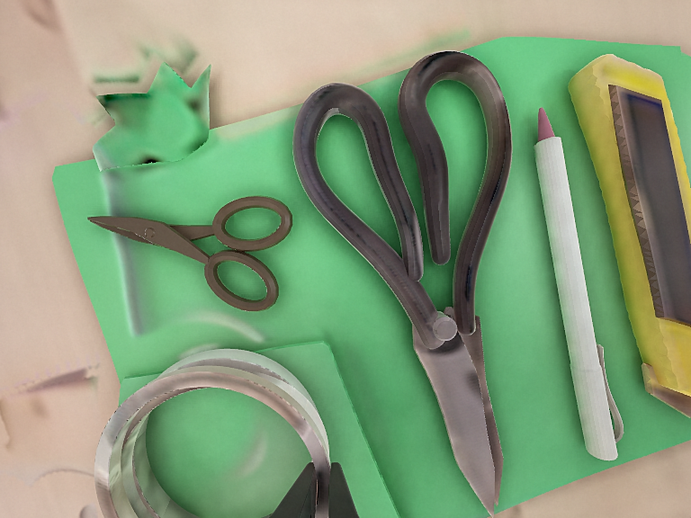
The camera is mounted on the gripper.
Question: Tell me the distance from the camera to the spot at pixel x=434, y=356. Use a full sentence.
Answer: The spot at pixel x=434, y=356 has a depth from the camera of 11.5cm.

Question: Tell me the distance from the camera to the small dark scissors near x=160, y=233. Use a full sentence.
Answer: The small dark scissors near x=160, y=233 have a depth from the camera of 11.2cm.

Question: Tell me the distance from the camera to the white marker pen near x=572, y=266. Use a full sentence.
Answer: The white marker pen near x=572, y=266 has a depth from the camera of 11.1cm.

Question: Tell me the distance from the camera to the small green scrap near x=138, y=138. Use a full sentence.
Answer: The small green scrap near x=138, y=138 has a depth from the camera of 11.4cm.

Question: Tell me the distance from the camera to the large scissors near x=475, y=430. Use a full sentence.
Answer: The large scissors near x=475, y=430 have a depth from the camera of 11.7cm.

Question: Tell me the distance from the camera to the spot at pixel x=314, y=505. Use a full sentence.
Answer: The spot at pixel x=314, y=505 has a depth from the camera of 9.6cm.

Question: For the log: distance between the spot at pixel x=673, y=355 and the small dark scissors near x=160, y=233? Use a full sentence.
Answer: The small dark scissors near x=160, y=233 lie at a distance from the spot at pixel x=673, y=355 of about 21.5cm.

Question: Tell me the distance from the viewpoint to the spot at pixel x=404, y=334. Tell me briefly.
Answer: The spot at pixel x=404, y=334 sits 12.1cm from the camera.

